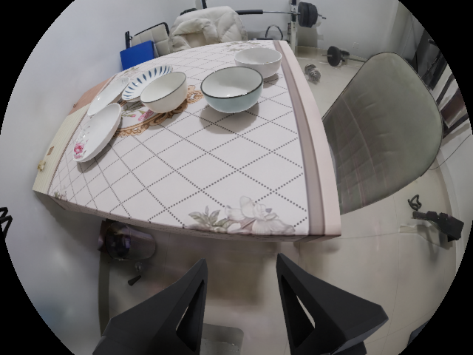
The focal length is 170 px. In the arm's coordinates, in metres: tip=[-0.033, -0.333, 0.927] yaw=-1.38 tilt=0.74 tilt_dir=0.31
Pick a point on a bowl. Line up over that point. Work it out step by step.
Bowl: pixel (233, 86)
Going straight down, the gripper lands at: (256, 252)
Gap right in the picture ≈ -0.013 m
Gap up in the picture ≈ 0.328 m
Picture right, in the arm's axes = (cos(yaw), sin(yaw)) = (cos(-1.38), sin(-1.38)) = (0.190, -0.982)
Picture up, in the arm's axes = (-sin(yaw), cos(yaw)) = (0.982, 0.190)
Move = gap right × picture right + gap up × picture up = -0.013 × (0.190, -0.982) + 0.328 × (0.982, 0.190) = (0.320, 0.075) m
New position = tip + move = (-0.033, -0.333) + (0.320, 0.075) = (0.287, -0.258) m
Distance to move = √(0.320² + 0.075²) = 0.329 m
Lined up already (within 0.02 m)? 0.329 ≥ 0.02, so no
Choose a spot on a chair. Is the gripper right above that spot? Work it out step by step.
Chair: pixel (400, 139)
Going straight down, the gripper lands at: (256, 252)
Gap right in the picture ≈ 0.387 m
Gap up in the picture ≈ 0.190 m
Picture right, in the arm's axes = (cos(yaw), sin(yaw)) = (cos(-1.38), sin(-1.38)) = (0.190, -0.982)
Picture up, in the arm's axes = (-sin(yaw), cos(yaw)) = (0.982, 0.190)
Move = gap right × picture right + gap up × picture up = 0.387 × (0.190, -0.982) + 0.190 × (0.982, 0.190) = (0.260, -0.344) m
New position = tip + move = (-0.033, -0.333) + (0.260, -0.344) = (0.227, -0.677) m
Distance to move = √(0.260² + (-0.344)²) = 0.431 m
Lined up (within 0.02 m)? 0.431 ≥ 0.02, so no
